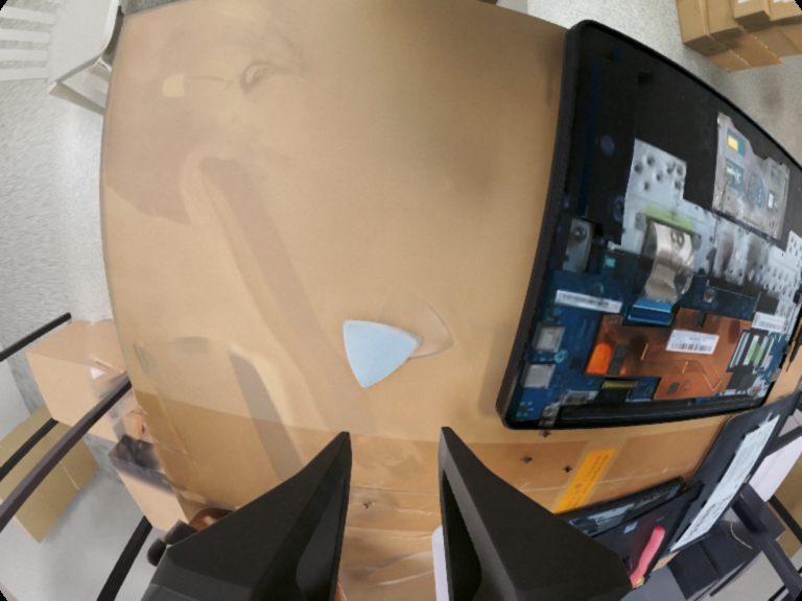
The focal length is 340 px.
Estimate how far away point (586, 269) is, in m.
0.139
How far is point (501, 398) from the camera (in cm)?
16.3
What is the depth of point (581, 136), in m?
0.119
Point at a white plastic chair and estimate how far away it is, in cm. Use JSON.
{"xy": [94, 74], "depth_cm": 60.8}
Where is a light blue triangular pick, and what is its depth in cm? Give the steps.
Position in the image: (366, 342)
Endpoints: (347, 358), (403, 330)
Size in pixels = √((403 - 347)² + (358 - 330)²) = 63 px
Real size ≈ 3.1 cm
Depth = focal length · real size / size in pixels = 340 · 3.1 / 63 = 16.7 cm
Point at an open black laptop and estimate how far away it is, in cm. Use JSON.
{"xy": [653, 267], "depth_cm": 13.0}
